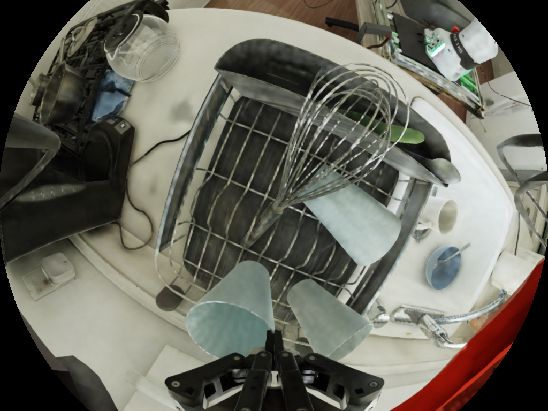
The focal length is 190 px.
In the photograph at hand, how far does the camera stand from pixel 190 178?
0.247 m

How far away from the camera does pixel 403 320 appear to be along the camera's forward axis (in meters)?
0.337

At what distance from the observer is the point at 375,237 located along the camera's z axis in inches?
7.83

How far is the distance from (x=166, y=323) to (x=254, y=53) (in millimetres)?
436

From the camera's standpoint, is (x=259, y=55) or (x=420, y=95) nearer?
(x=259, y=55)

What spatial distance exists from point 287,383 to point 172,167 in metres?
0.374

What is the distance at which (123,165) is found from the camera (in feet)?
1.023

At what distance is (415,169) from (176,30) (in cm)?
57.4

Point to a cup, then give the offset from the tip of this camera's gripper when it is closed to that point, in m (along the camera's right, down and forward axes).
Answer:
[339, 320], offset (0.080, 0.018, 0.048)

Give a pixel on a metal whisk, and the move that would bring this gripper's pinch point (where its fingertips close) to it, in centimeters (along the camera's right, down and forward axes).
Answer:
(260, 223), offset (-1.7, -9.9, 10.3)

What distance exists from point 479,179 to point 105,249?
0.967 metres

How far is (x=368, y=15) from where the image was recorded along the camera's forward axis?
355 mm

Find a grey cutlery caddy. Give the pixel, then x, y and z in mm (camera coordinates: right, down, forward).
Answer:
(234,62), at (-47, -170, 179)

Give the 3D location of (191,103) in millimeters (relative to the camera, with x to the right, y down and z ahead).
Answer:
(-161, -201, 311)

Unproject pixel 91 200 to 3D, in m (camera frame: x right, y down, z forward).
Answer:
(-0.351, -0.010, 0.247)

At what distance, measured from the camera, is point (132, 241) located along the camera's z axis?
358mm

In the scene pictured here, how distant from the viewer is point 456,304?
38.2 cm

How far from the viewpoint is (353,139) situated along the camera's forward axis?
233 millimetres

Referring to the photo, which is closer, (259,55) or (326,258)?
(259,55)
